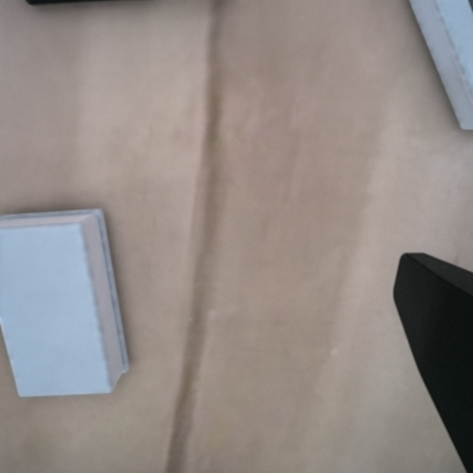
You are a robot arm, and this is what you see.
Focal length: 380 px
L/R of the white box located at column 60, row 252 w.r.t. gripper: left
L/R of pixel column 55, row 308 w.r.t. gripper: left
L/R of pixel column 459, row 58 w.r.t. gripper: right
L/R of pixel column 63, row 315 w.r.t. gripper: left
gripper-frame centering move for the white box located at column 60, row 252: left by 3.9 centimeters, down by 1.2 centimeters
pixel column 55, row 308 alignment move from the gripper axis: left by 4.3 centimeters, down by 2.9 centimeters
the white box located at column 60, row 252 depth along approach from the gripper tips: 3.3 centimeters
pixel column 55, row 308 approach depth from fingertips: 3.0 centimeters
